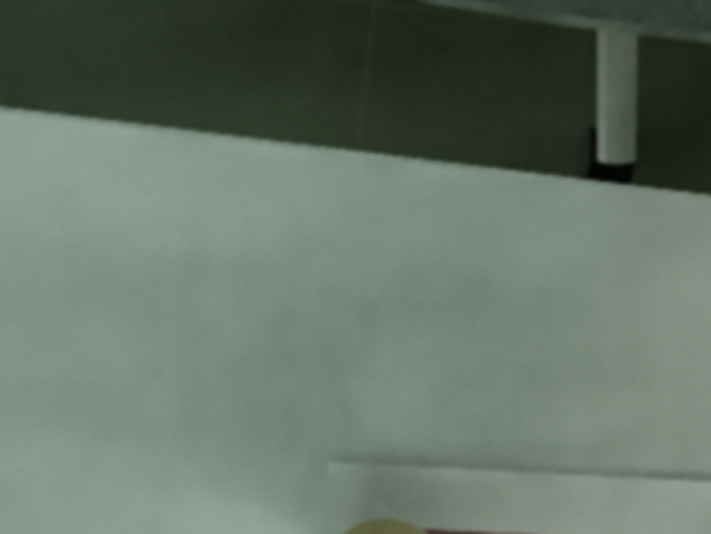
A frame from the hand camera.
point <350, 161> depth value = 212 millimeters
depth at point <263, 329> = 217 millimeters
3D distance between point <263, 329> and point <317, 414> = 22 millimeters
point <480, 483> depth from viewpoint = 217 millimeters
point <487, 74> → point <102, 90> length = 364 millimeters
point <317, 414> depth estimate = 218 millimeters
point <487, 74> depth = 934 millimeters
point <683, 360> distance from lens = 214 millimeters
